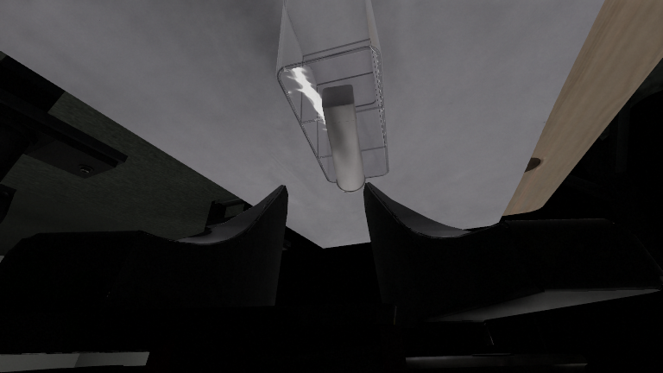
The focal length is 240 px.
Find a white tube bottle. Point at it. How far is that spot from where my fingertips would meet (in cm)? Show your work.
Where the fingertips would meet: at (324, 181), depth ≈ 14.6 cm
White tube bottle: at (351, 169), depth ≈ 17.7 cm
Ahead = object depth - fingertip depth = 17.7 - 14.6 = 3.1 cm
Right of the fingertips ≈ 1.9 cm
Down from the fingertips ≈ -0.9 cm
Total distance = √(ahead² + right² + down²) = √(3.1² + 1.9² + (-0.9)²) = 3.7 cm
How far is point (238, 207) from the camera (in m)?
1.93
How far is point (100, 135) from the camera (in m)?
1.20
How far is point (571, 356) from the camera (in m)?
0.03
